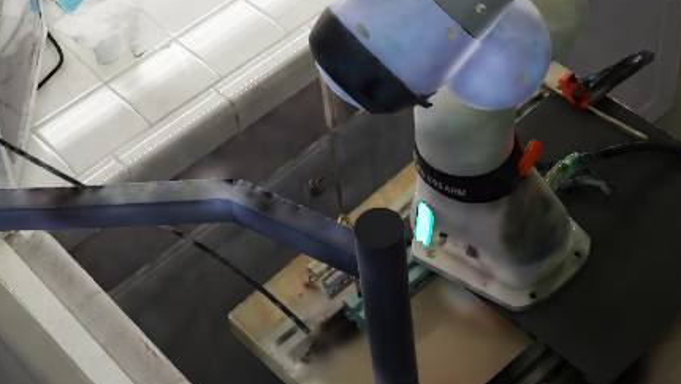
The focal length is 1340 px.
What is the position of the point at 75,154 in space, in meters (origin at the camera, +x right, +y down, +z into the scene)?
(-0.325, -0.046, 1.638)

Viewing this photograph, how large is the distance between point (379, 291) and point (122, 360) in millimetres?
512

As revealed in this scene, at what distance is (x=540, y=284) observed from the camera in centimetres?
157.3

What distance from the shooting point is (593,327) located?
5.055ft

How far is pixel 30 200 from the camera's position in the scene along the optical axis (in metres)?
1.086

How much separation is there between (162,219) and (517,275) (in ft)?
1.908

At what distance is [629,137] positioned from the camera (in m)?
1.708

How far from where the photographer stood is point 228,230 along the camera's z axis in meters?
1.850

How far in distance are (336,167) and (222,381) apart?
0.383 metres

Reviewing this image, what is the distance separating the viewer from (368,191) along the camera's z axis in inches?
80.51

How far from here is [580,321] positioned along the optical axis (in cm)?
154.7

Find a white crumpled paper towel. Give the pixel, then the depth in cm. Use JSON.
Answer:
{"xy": [114, 18], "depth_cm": 176.2}

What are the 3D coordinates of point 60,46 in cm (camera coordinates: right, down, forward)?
(-37.0, -19.1, 175.8)

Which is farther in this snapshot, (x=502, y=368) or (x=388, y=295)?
(x=502, y=368)

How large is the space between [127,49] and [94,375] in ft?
1.590

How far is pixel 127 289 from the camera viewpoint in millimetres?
1771
